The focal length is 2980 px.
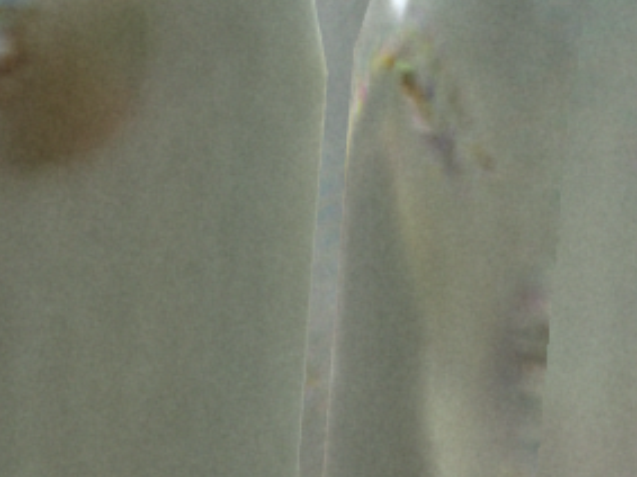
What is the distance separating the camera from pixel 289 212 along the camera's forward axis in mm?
296

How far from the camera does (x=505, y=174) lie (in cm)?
29.7

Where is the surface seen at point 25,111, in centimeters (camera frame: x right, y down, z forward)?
(-2.7, -1.2, 27.1)

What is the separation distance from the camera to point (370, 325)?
0.315 metres

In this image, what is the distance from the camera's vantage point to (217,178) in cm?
28.4

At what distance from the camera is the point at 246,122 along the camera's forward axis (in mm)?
285

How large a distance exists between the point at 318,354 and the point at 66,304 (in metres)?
0.114

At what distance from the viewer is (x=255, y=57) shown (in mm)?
287

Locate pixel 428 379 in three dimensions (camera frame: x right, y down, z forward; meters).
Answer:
(0.011, 0.014, 0.307)

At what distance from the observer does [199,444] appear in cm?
28.9

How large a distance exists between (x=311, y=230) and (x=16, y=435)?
0.043m

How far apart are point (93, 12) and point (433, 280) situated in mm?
52

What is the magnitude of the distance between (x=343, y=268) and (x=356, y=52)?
0.023 meters

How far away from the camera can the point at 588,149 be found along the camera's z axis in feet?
0.960

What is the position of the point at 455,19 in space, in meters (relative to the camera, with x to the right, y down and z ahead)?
(0.014, -0.022, 0.302)

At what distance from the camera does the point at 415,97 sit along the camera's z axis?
30.6cm
